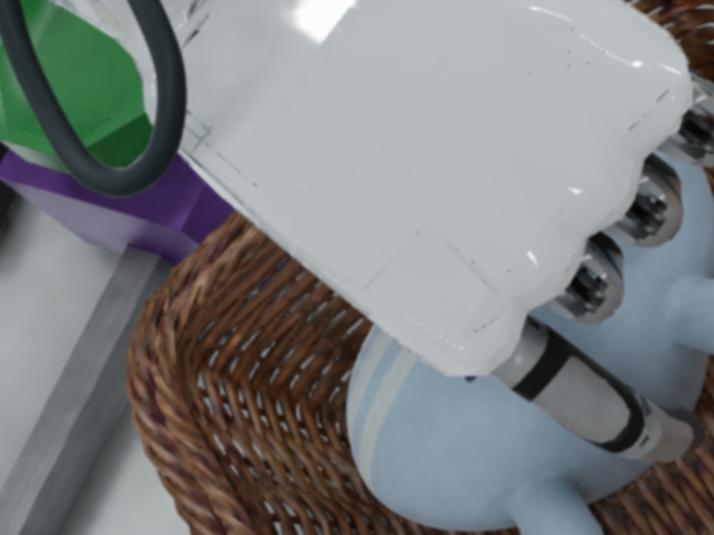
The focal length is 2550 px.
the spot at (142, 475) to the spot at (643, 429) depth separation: 6.8 inches
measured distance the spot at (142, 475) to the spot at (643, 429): 8.3 inches
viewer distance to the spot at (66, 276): 29.5 inches
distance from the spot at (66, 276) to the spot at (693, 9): 8.6 inches
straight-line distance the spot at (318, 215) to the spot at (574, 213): 2.0 inches
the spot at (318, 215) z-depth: 19.6 inches
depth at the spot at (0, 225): 30.1 inches
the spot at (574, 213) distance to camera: 19.5 inches
